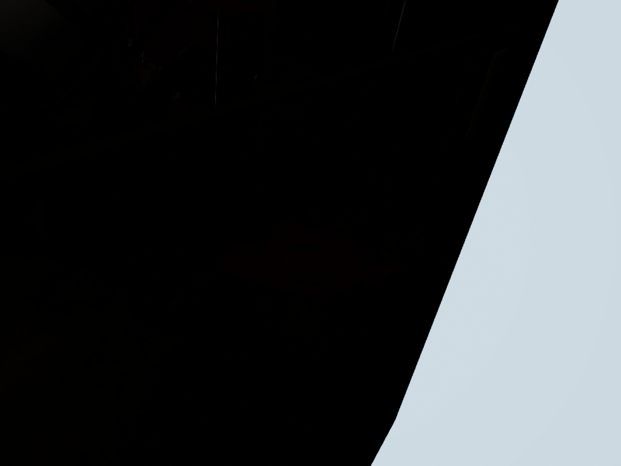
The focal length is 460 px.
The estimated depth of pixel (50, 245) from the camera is 9.4 inches.
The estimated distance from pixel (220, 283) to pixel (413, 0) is 21.6 inches.
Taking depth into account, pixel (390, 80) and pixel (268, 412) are 24.7 inches apart.
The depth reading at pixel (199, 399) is 15.3 inches.
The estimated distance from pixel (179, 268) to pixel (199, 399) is 7.2 inches.
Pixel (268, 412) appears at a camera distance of 15.3 inches.
